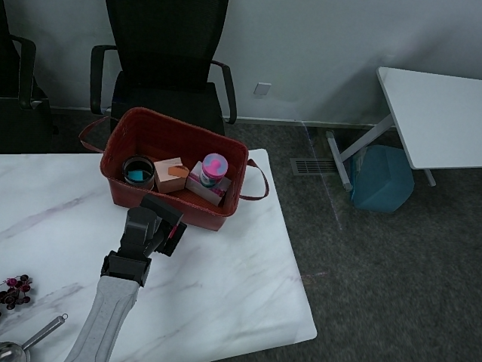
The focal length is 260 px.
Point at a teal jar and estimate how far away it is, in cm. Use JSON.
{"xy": [205, 177], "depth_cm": 76.3}
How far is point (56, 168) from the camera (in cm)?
79.2
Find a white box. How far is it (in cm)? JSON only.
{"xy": [192, 184], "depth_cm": 83.8}
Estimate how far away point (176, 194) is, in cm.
86.2
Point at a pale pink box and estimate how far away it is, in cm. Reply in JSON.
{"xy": [173, 180], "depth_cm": 78.3}
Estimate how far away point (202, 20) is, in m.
1.074
